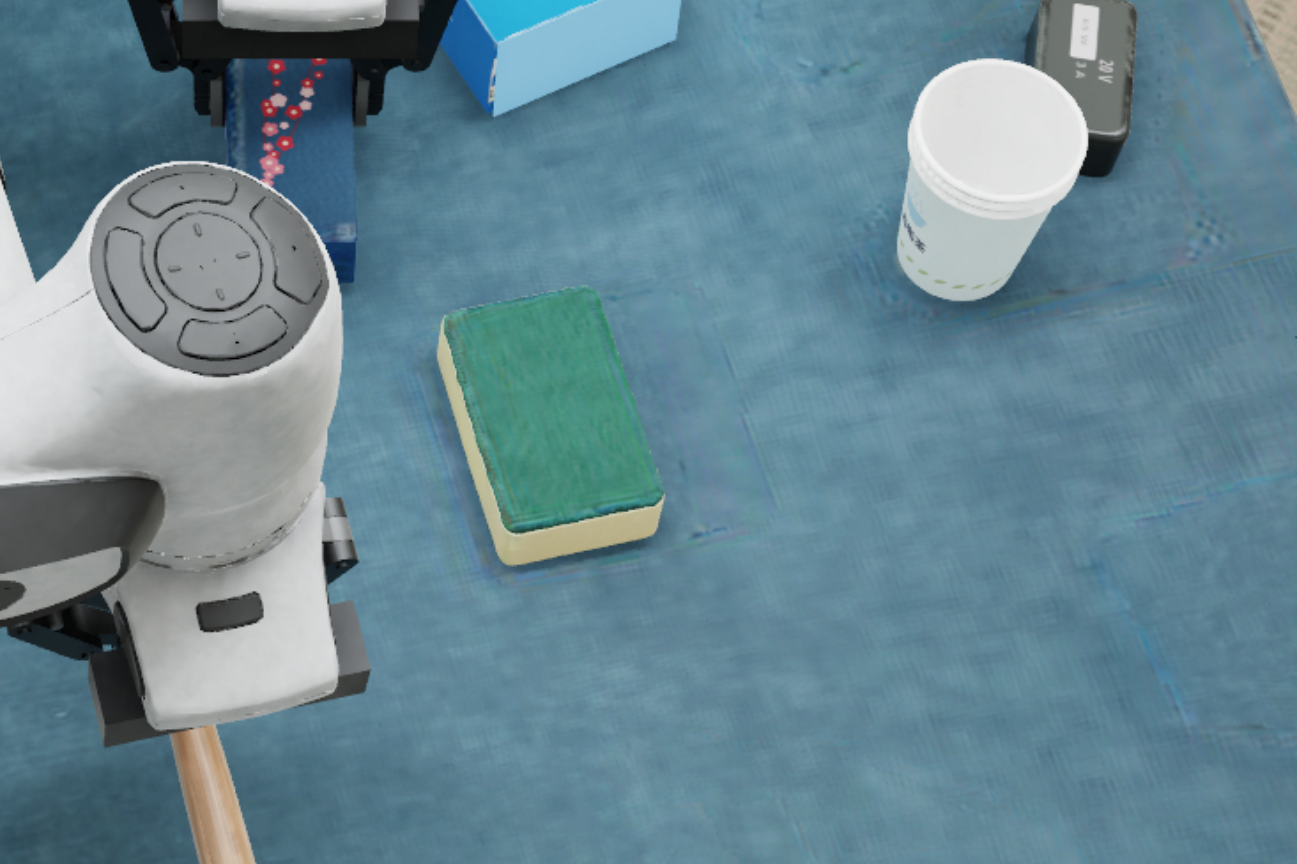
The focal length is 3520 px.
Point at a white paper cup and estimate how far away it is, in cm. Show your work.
Position in the image: (993, 137)
Opposite edges: (942, 72), (1058, 189)
Span in the image = √((1058 - 942)² + (189 - 72)²) = 165 px
Physical span ≈ 7.1 cm
Distance = focal length × physical span / span in the image = 3520 × 7.1 / 165 = 151.5 cm
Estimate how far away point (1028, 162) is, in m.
1.506
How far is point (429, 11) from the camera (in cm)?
144.6
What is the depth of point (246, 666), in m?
1.135
